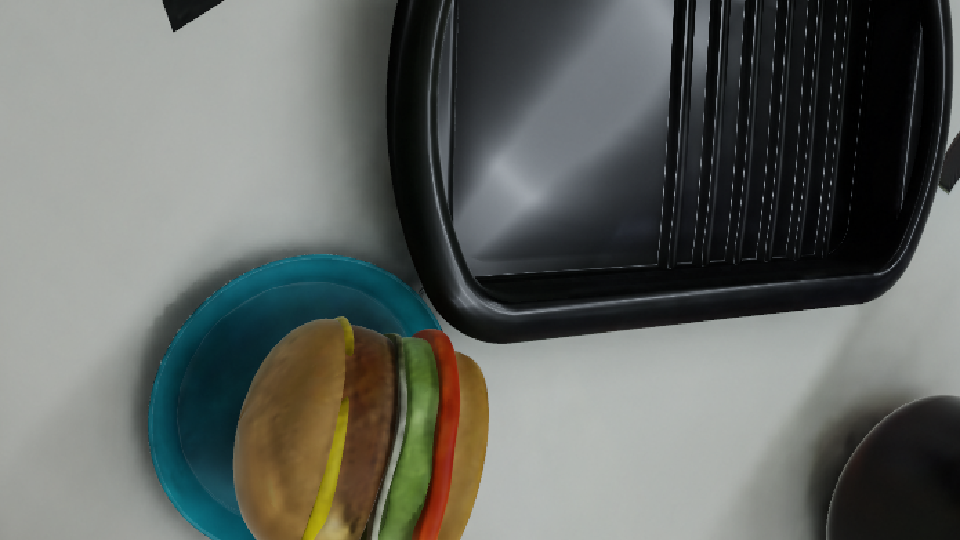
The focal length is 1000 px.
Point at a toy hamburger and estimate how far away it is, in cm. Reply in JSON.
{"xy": [386, 448], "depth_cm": 26.4}
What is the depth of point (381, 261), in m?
0.33
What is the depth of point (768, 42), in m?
0.40
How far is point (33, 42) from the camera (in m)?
0.27
